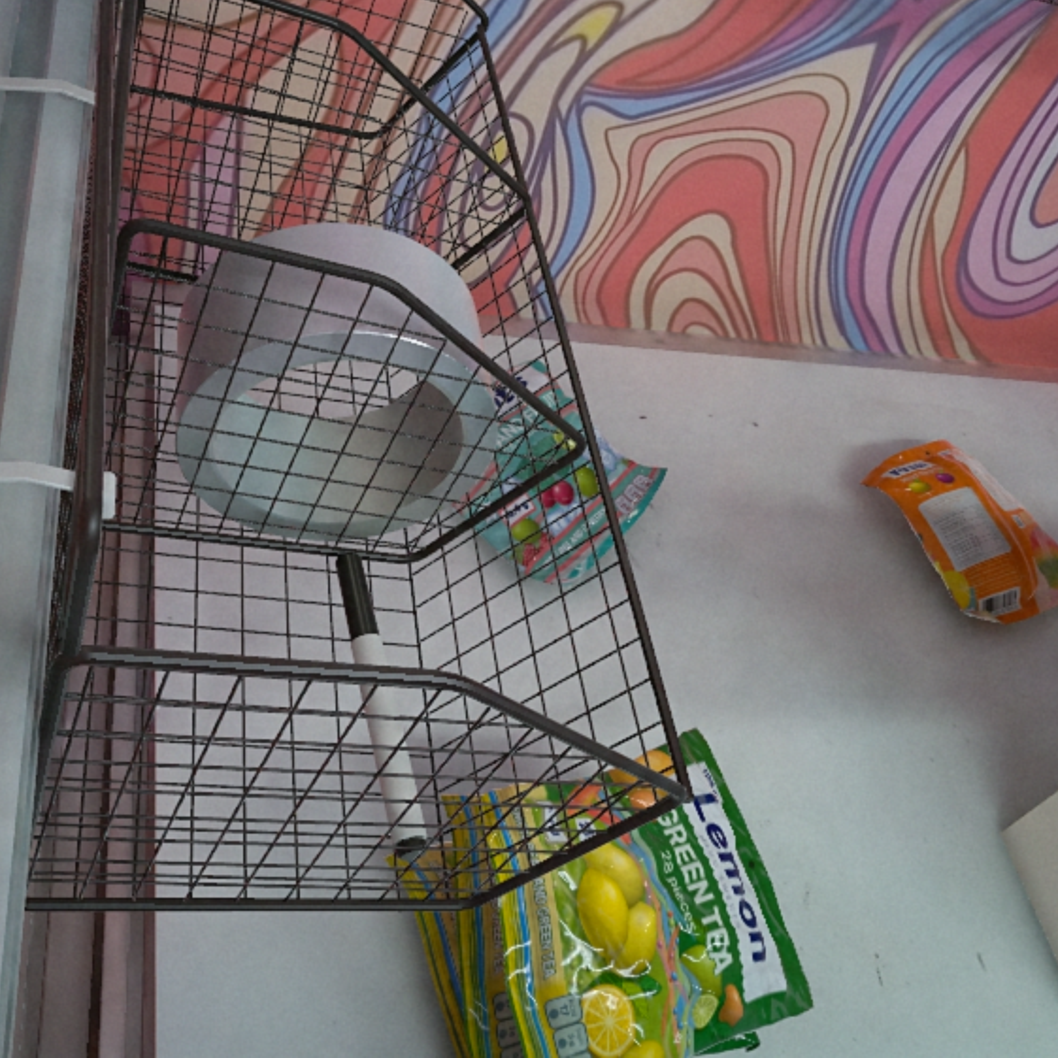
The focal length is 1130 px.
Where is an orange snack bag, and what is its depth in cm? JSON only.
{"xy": [1030, 579], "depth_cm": 80.0}
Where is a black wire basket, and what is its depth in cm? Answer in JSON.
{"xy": [91, 498], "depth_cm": 16.3}
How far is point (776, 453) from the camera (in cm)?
86.2
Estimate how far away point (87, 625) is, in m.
0.671
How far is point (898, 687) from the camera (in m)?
0.747
